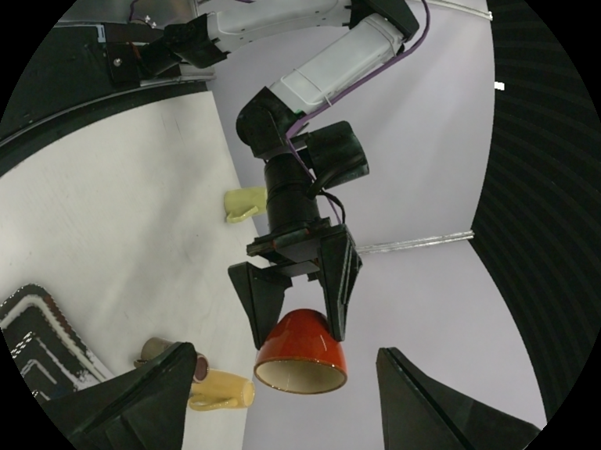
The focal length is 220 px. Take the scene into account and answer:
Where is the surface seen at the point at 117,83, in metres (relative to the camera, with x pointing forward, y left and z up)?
(0.194, 0.271, 0.210)

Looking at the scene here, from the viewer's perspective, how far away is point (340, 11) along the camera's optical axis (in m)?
0.187

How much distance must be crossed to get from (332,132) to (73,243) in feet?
1.068

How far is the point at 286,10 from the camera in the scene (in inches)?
7.36

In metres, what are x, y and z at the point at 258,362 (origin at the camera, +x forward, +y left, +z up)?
(0.120, 0.027, -0.088)

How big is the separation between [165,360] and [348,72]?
0.291 m

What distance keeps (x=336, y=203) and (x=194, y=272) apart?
1.026ft

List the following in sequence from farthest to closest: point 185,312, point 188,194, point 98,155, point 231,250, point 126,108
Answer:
point 231,250 → point 188,194 → point 185,312 → point 126,108 → point 98,155

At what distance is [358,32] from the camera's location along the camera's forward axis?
0.185m

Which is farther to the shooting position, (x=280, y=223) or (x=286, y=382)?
(x=280, y=223)

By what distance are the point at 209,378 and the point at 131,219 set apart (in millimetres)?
300

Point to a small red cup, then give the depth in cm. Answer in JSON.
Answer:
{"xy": [316, 366], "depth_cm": 15.7}

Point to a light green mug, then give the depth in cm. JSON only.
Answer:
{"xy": [253, 203], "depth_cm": 53.7}

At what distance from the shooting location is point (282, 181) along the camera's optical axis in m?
0.231

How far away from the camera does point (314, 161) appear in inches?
9.06

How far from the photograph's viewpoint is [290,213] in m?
0.212

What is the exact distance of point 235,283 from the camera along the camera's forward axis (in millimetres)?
178

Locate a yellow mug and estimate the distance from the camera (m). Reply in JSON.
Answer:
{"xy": [235, 389], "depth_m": 0.286}

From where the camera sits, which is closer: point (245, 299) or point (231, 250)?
point (245, 299)

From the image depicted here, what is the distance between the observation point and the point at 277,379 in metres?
0.144
